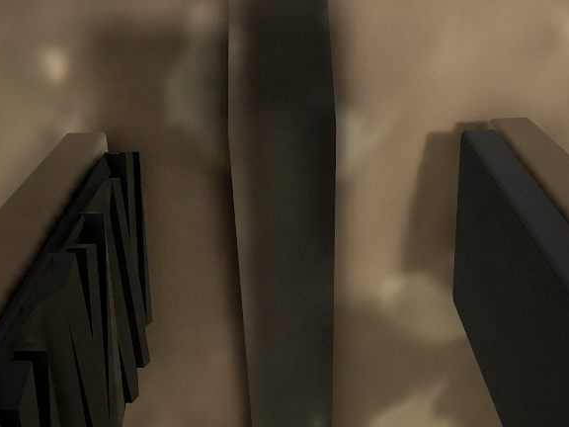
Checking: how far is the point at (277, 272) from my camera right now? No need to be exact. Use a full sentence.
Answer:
From the viewpoint of this photo, the point at (277, 272) is 4 inches away.
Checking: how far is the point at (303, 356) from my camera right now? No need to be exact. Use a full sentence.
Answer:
From the viewpoint of this photo, the point at (303, 356) is 4 inches away.
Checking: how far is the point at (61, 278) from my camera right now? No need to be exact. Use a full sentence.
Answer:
From the viewpoint of this photo, the point at (61, 278) is 2 inches away.
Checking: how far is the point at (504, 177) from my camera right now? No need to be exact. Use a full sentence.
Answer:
From the viewpoint of this photo, the point at (504, 177) is 3 inches away.
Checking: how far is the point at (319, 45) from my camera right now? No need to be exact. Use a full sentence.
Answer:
From the viewpoint of this photo, the point at (319, 45) is 3 inches away.
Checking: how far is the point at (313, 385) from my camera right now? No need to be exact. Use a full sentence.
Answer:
From the viewpoint of this photo, the point at (313, 385) is 4 inches away.
